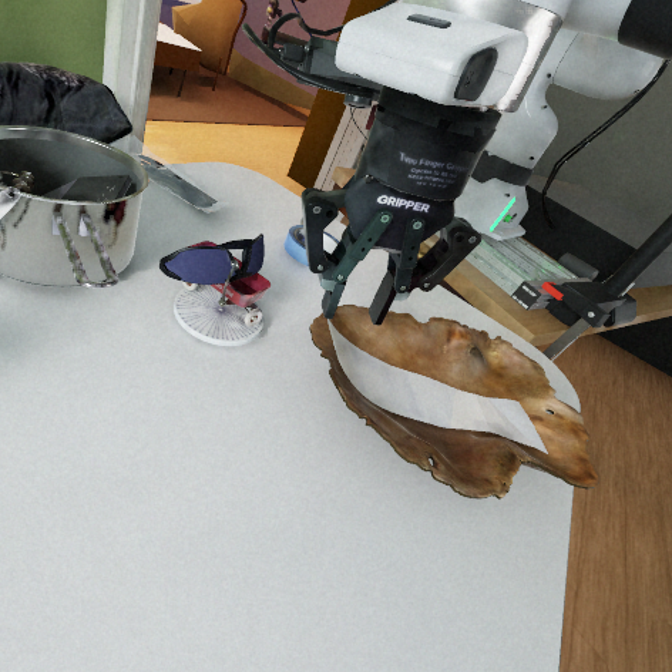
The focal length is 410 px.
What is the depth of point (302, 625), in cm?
26.0
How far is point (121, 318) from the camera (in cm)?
41.8
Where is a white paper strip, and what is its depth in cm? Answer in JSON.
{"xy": [393, 382], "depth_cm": 44.9}
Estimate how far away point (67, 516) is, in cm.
26.5
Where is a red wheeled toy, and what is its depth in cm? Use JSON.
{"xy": [237, 294], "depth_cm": 43.4}
